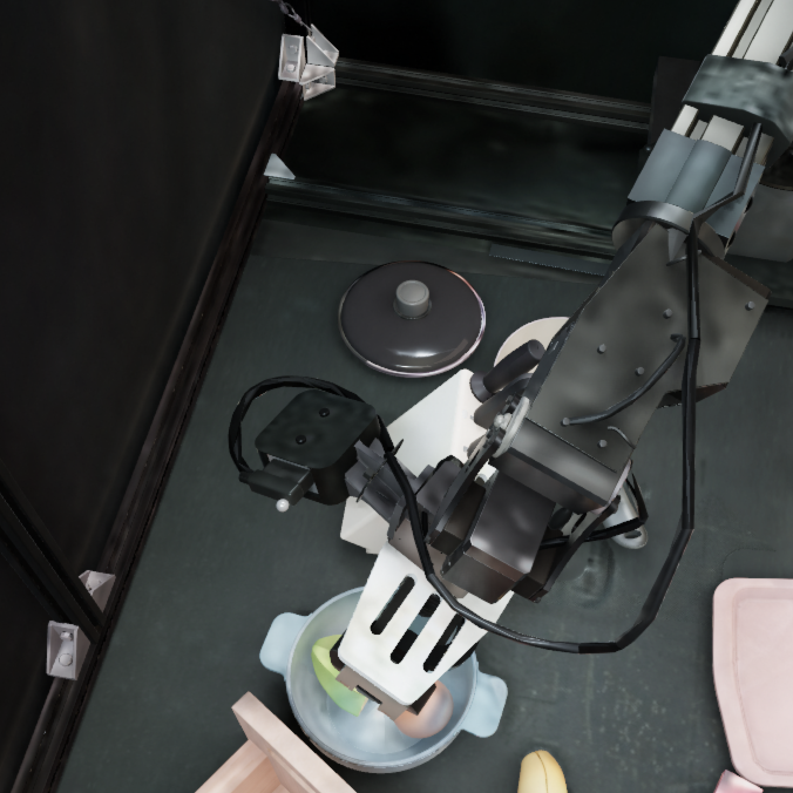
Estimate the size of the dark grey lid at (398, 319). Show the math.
Real span ≈ 12.1 cm
Opposite edges: (338, 319), (485, 319)
Span in pixels = 485 - 338 = 147 px
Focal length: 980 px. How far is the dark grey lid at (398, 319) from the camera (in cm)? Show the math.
Depth = focal length · real span / span in pixels = 980 · 12.1 / 147 = 80.7 cm
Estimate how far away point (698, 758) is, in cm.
64.5
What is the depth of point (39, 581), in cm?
58.2
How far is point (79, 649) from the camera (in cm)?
63.2
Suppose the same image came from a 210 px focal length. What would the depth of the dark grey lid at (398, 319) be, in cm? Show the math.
Depth = focal length · real span / span in pixels = 210 · 12.1 / 147 = 17.3 cm
